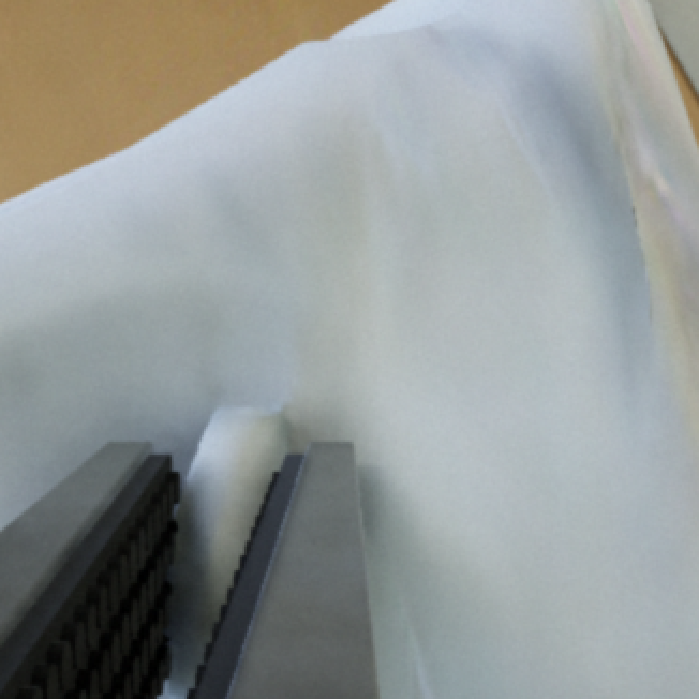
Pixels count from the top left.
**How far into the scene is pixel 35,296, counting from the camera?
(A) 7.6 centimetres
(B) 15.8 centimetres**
(B) 15.8 centimetres

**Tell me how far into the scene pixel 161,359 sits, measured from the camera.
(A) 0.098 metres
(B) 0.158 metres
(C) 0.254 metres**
(B) 0.158 metres

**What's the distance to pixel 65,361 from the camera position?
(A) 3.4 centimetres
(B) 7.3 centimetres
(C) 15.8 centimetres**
(C) 15.8 centimetres

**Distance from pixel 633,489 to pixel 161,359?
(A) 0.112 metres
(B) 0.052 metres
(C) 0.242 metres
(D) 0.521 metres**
(B) 0.052 metres

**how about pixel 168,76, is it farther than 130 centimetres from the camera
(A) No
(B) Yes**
(A) No

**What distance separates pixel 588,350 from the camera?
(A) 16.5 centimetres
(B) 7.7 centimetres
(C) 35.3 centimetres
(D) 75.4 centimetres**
(A) 16.5 centimetres

